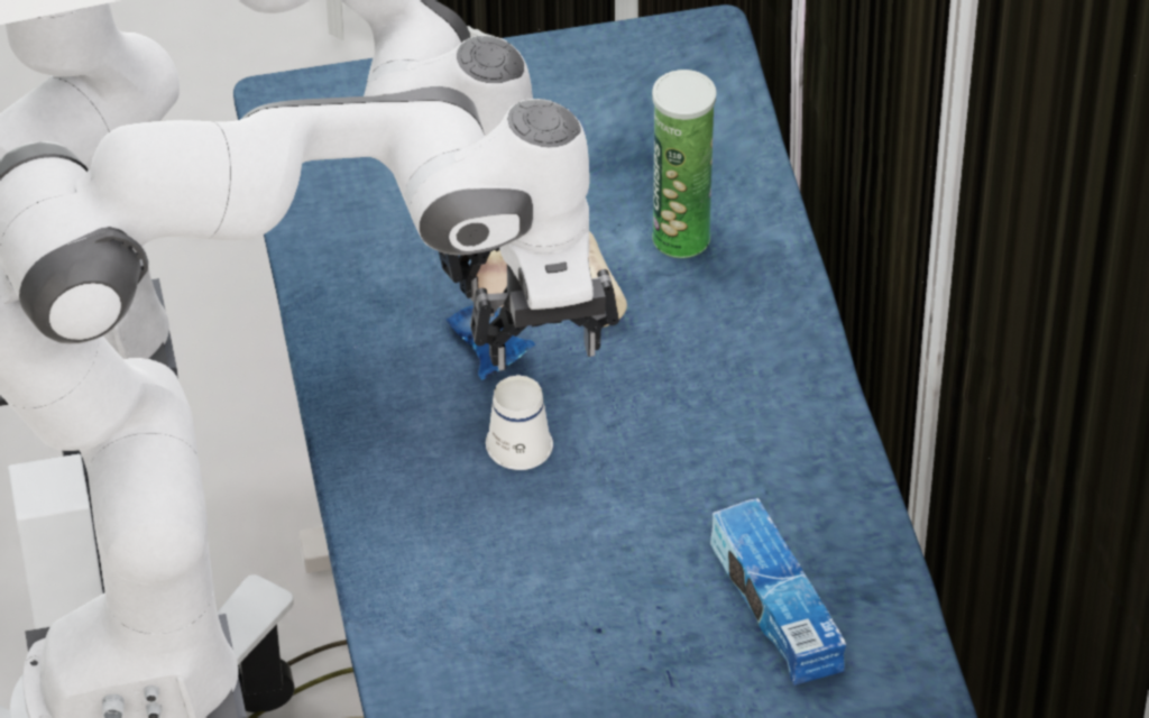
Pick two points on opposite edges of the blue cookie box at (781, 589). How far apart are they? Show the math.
Real size: about 7.2 cm
Endpoints: (750, 609), (805, 575)
Apparent size = sqrt((805 - 750)^2 + (609 - 575)^2) = 65 px
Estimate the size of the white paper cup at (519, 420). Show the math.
Real size: about 10.5 cm
Endpoints: (519, 376), (519, 470)
Apparent size = 470 - 376 = 94 px
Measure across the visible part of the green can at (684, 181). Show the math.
Real size: about 6.6 cm
Endpoints: (653, 181), (711, 182)
Apparent size = sqrt((711 - 653)^2 + (182 - 181)^2) = 58 px
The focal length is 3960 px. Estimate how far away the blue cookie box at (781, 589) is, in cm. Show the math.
Distance = focal length * real size / apparent size = 3960 * 7.2 / 65 = 438.6 cm
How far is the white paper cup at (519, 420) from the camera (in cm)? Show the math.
Distance = focal length * real size / apparent size = 3960 * 10.5 / 94 = 442.3 cm
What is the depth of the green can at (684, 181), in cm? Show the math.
Distance = focal length * real size / apparent size = 3960 * 6.6 / 58 = 450.6 cm
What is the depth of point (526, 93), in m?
4.126
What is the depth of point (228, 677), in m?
4.134
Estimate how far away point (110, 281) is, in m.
3.596
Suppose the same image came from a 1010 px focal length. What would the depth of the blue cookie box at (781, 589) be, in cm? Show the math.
Distance = focal length * real size / apparent size = 1010 * 7.2 / 65 = 111.9 cm
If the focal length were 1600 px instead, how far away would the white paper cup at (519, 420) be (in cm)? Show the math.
Distance = focal length * real size / apparent size = 1600 * 10.5 / 94 = 178.7 cm
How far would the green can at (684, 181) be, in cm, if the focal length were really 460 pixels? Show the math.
Distance = focal length * real size / apparent size = 460 * 6.6 / 58 = 52.3 cm
